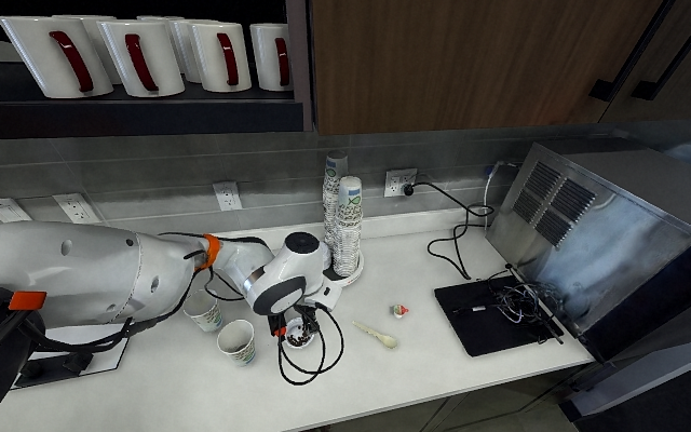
straight-line distance the spot at pixel (309, 86) to the white dish at (294, 328) (millimeters): 678
straight-line distance the mug at (70, 58) to the spot at pixel (314, 361) (millimeters): 774
straight-line distance the spot at pixel (36, 176) to the spot at pixel (327, 282) (millimeters): 864
straight-line distance the spot at pixel (11, 280) to the spot at pixel (204, 423) (millimeters): 591
